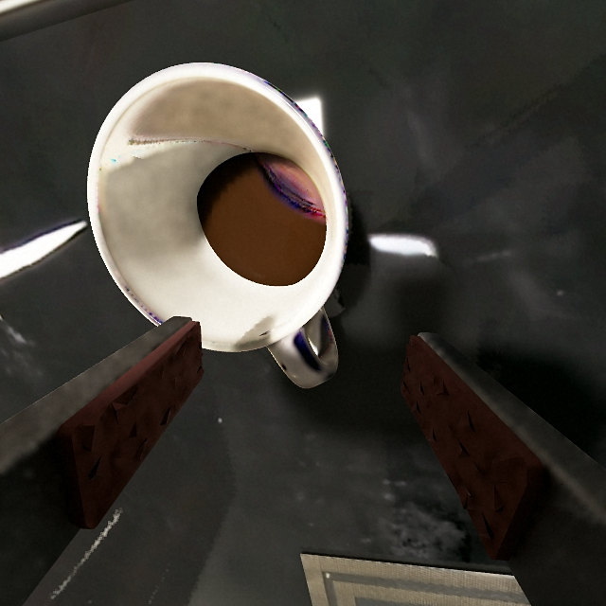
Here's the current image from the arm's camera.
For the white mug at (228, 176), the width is three inches.
